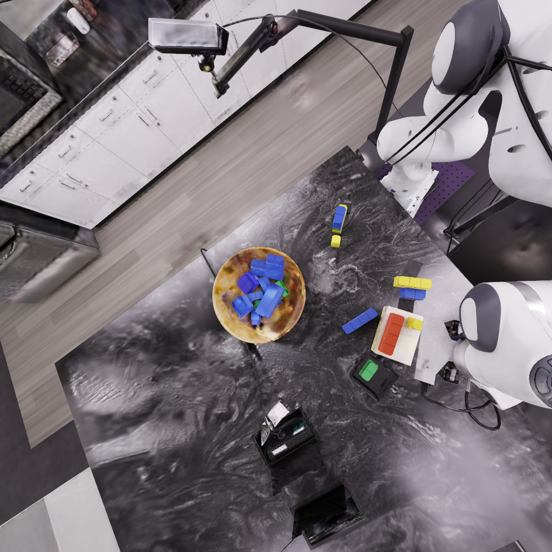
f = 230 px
The distance from the camera to the blue long toy brick at <355, 323> comes out to 78.5 cm.
The distance from the camera to the point at <76, 539> comes out to 82.8 cm.
The distance from the camera to the point at <428, 475> comes out to 71.3 cm.
The distance from the camera to the point at <417, 146> comes out to 45.3 cm.
